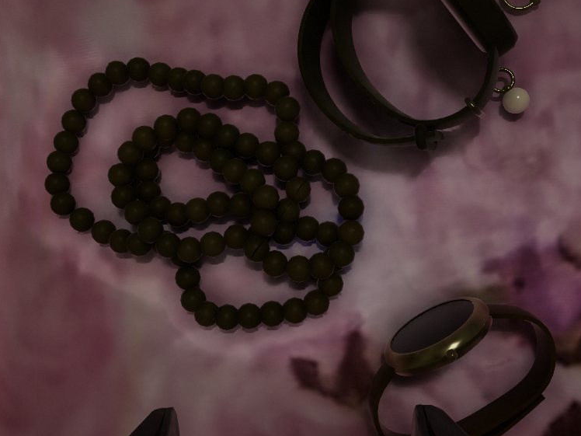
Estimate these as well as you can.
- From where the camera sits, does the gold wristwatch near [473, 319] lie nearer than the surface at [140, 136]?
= Yep.
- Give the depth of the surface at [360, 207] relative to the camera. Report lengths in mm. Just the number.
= 208
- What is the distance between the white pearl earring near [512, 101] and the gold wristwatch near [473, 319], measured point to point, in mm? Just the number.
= 71
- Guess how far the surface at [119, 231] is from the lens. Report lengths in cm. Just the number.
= 22.3
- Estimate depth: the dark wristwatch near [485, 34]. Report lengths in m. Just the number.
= 0.183
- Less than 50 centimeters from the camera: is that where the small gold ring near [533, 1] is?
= Yep.
